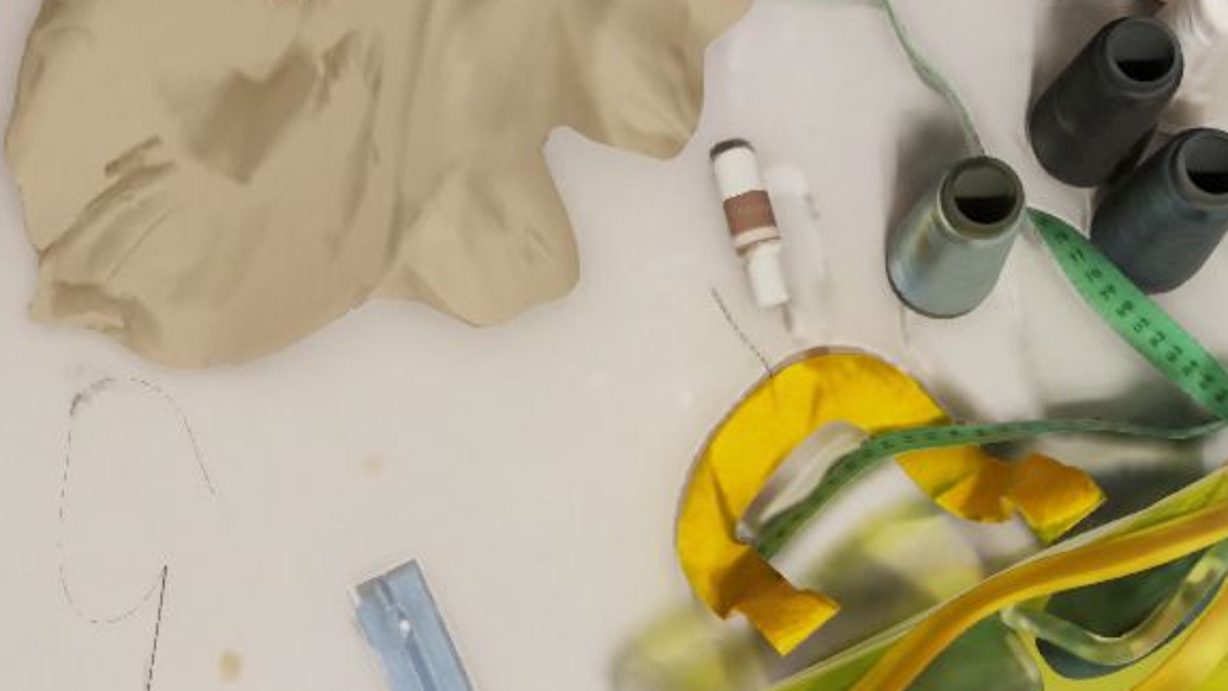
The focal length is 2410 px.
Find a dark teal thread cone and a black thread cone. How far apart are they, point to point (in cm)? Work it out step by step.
Dark teal thread cone: at (1137, 236), depth ≈ 99.3 cm
Black thread cone: at (1130, 52), depth ≈ 98.8 cm
Gap across the image ≈ 7.6 cm
Depth gap = 99.3 - 98.8 = 0.5 cm
Distance = √(gap across the image² + depth gap²) = √(7.6² + 0.5²) = 7.6 cm
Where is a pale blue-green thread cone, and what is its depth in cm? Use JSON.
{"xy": [955, 215], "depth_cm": 92.9}
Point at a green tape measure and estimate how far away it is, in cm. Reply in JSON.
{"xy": [1207, 377], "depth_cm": 101.7}
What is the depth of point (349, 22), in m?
1.012
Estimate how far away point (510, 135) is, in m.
1.004
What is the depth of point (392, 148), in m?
1.002
